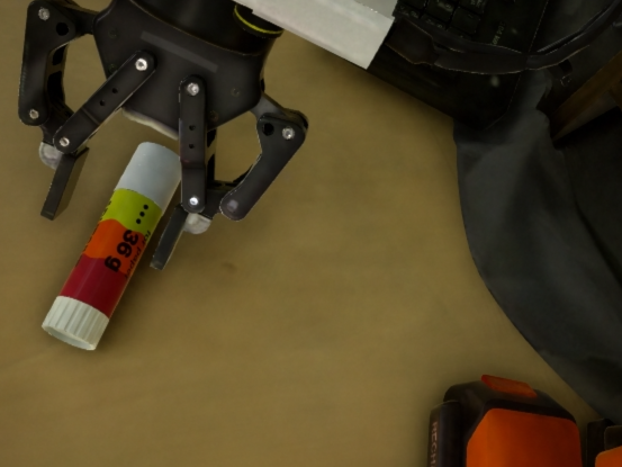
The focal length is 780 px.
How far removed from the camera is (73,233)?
430mm

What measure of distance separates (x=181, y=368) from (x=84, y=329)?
0.059 meters

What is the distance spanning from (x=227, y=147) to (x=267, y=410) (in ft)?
0.517

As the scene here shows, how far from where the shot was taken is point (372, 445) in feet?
1.413

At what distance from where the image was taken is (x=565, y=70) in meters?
0.306

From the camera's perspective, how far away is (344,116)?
50.0 cm

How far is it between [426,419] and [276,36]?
0.250m

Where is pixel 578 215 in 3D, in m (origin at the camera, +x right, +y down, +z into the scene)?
(0.178, -0.012, 0.512)

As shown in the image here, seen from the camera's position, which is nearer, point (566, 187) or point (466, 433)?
point (466, 433)

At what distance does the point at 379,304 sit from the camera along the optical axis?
1.512ft

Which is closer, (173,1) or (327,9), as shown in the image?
(327,9)

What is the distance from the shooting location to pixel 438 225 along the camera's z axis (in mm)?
490

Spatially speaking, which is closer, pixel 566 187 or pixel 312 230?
pixel 312 230

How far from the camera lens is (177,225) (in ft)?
1.292

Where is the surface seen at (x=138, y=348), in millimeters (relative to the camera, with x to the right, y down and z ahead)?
(-92, 61, 417)

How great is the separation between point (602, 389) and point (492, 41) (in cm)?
23.6

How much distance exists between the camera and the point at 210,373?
42.2 cm
